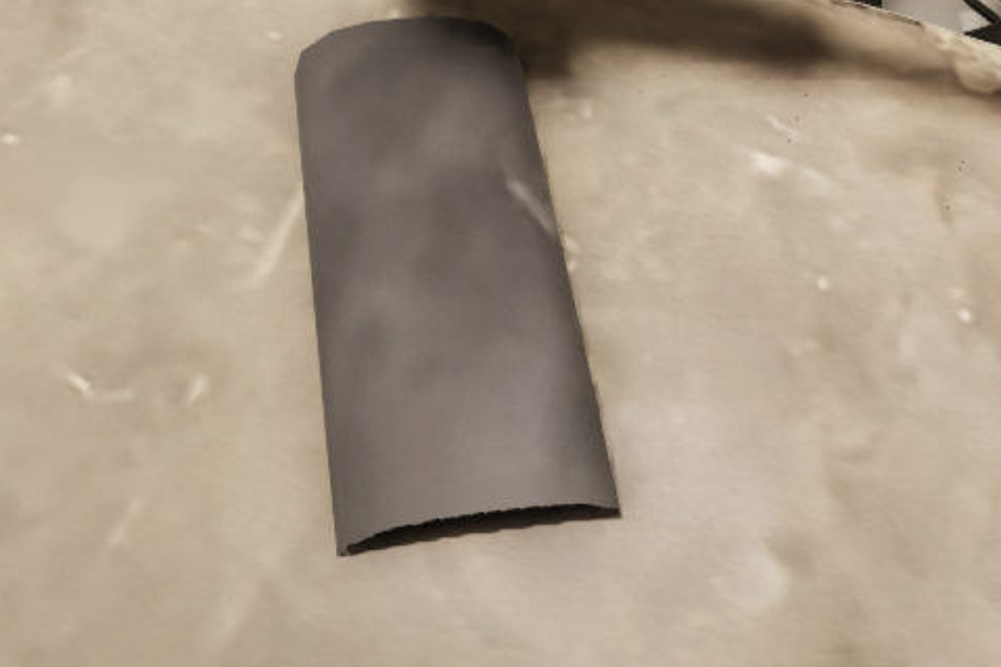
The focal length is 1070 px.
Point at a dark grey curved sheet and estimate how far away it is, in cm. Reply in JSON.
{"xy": [473, 406], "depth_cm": 19.1}
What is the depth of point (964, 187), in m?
0.247
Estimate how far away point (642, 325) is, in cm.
22.1
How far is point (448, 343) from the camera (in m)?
0.196
